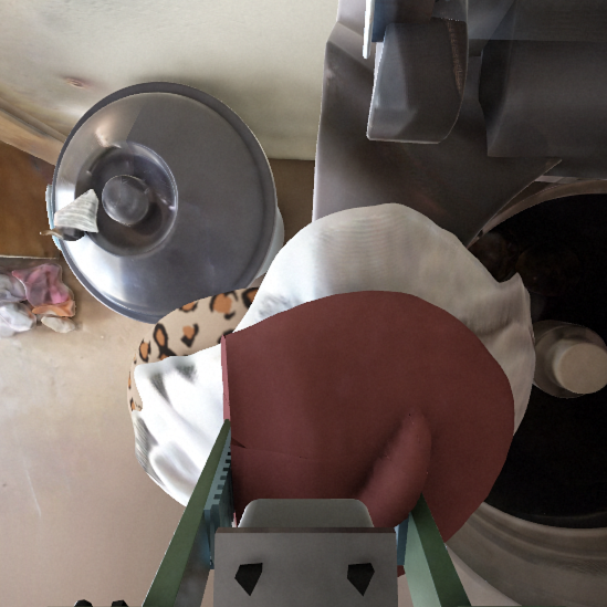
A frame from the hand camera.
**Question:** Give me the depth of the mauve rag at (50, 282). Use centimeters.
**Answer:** about 130.4 cm

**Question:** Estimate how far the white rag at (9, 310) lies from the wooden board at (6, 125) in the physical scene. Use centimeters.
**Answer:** about 68.7 cm

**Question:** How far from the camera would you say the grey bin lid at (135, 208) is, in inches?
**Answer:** about 24.5 in

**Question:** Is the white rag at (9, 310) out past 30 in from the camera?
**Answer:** yes

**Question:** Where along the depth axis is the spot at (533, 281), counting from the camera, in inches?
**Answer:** about 31.5 in

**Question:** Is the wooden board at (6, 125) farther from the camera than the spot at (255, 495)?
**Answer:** yes

